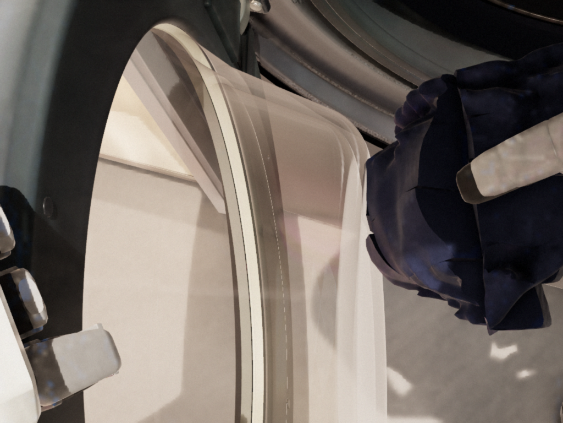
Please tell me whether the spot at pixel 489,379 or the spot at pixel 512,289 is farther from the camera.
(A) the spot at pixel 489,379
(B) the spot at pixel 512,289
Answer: A
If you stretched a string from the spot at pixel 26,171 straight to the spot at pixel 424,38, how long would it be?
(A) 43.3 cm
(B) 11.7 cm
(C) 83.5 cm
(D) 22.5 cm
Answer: A
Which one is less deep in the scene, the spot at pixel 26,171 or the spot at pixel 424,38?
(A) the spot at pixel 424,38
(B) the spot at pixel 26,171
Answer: B
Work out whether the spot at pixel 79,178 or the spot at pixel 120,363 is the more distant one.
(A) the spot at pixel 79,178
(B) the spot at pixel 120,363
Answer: A
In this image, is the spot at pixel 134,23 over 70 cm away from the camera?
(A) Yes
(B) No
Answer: B
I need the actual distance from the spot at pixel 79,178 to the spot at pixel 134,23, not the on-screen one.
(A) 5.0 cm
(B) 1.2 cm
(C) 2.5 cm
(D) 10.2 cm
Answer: D
